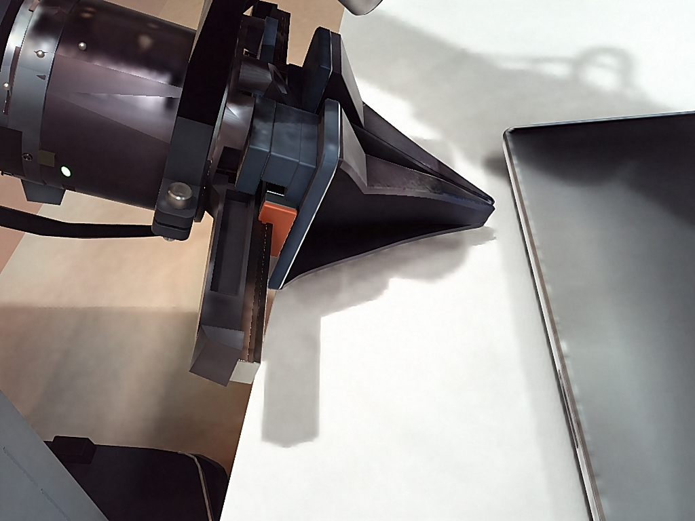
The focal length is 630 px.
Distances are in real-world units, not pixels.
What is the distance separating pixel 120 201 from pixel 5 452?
19.48 inches

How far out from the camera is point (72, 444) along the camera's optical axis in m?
0.85

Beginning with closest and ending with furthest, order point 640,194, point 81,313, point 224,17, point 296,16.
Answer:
1. point 224,17
2. point 640,194
3. point 81,313
4. point 296,16

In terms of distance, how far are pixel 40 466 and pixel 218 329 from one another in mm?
594

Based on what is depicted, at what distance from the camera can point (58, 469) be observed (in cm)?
66.4

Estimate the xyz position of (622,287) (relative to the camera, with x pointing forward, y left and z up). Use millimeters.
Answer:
(202, -88, -9)

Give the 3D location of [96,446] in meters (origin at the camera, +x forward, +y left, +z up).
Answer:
(0.878, 0.351, -0.261)

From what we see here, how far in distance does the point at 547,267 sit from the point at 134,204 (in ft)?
0.45

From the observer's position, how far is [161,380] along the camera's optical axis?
1.10m

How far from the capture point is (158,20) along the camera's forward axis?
0.18 m

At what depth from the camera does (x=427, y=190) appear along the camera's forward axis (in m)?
0.21

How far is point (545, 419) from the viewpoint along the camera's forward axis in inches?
7.61

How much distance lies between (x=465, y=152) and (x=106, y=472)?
0.77 meters

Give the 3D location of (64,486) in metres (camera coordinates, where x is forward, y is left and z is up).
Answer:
(0.673, 0.303, -0.242)

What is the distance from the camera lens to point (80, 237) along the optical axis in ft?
0.74

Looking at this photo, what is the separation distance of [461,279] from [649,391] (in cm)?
7.6

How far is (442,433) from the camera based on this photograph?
19.4 cm

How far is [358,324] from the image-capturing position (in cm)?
22.4

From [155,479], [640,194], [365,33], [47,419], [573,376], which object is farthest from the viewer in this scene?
[47,419]

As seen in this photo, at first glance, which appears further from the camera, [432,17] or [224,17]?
[432,17]

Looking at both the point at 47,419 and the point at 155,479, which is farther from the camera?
the point at 47,419

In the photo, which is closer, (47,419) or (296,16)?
(47,419)

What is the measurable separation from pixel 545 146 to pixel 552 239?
0.05 meters
